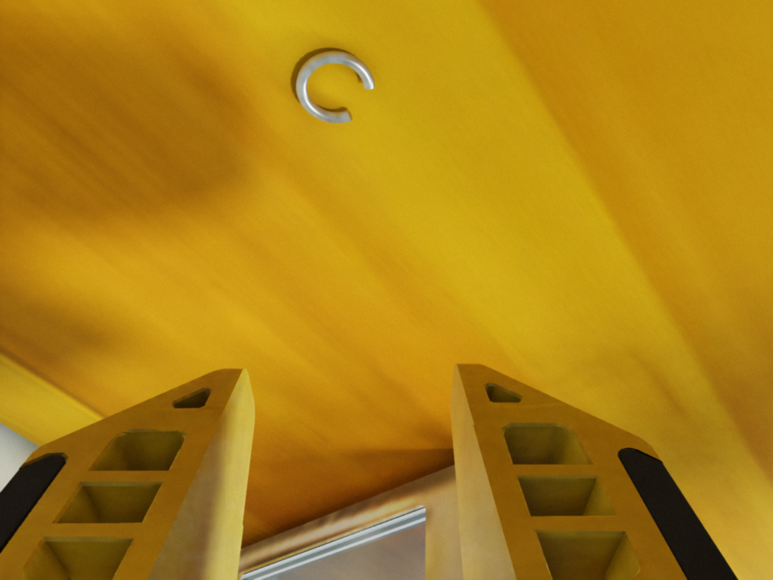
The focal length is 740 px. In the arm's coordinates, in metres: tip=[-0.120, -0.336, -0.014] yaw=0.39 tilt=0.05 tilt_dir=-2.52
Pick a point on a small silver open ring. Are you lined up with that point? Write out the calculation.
Small silver open ring: at (306, 100)
Going straight down, the gripper lands at: (377, 141)
Error right in the image ≈ -0.017 m
Error up in the image ≈ 0.014 m
Image right, in the arm's axes = (cos(yaw), sin(yaw)) = (cos(0.39), sin(0.39)) = (0.925, 0.380)
Image up, in the arm's axes = (-sin(yaw), cos(yaw)) = (-0.380, 0.925)
Move = error right · image right + error up · image up = -0.017 · (0.925, 0.380) + 0.014 · (-0.380, 0.925) = (-0.021, 0.006) m
Goal = tip + move = (-0.120, -0.336) + (-0.021, 0.006) = (-0.141, -0.330) m
Length of the move = √((-0.021)² + 0.006²) = 0.022 m
Lined up (within 0.02 m)? 0.022 ≥ 0.02, so no
